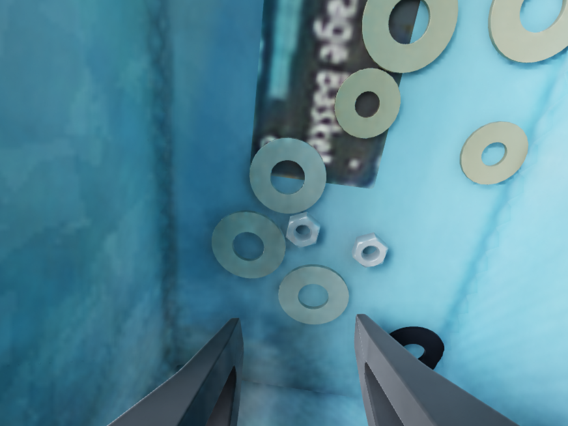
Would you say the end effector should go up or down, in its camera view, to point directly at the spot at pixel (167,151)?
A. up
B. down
A
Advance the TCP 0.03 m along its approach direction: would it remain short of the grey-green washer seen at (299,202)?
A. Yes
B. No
B
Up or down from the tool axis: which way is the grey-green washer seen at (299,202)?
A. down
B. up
B
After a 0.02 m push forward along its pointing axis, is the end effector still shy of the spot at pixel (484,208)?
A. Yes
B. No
B
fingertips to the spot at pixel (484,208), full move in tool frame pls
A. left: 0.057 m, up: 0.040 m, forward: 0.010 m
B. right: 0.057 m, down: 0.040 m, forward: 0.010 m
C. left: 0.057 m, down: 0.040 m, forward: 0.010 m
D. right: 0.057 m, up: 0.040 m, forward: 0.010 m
D
